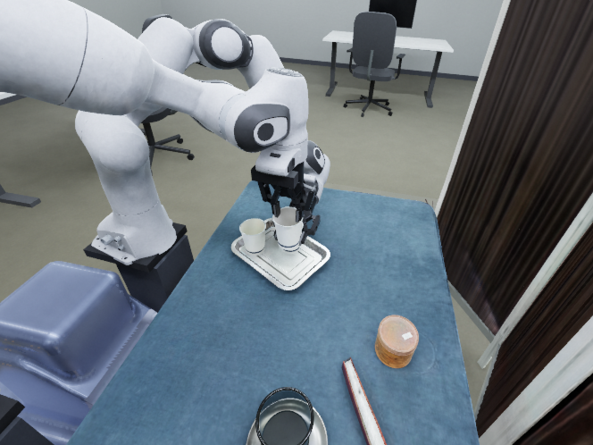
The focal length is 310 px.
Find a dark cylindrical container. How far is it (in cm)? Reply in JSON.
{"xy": [282, 408], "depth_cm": 57.2}
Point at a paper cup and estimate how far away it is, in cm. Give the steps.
Location: (291, 235)
Edges: (284, 207), (294, 248)
Span in pixels = √((294 − 284)² + (248 − 207)²) = 42 px
True span ≈ 10.8 cm
Distance from the camera = focal length × true span / span in pixels = 310 × 10.8 / 42 = 79.7 cm
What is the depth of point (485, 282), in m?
1.298
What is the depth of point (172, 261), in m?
0.916
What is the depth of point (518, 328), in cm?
110.7
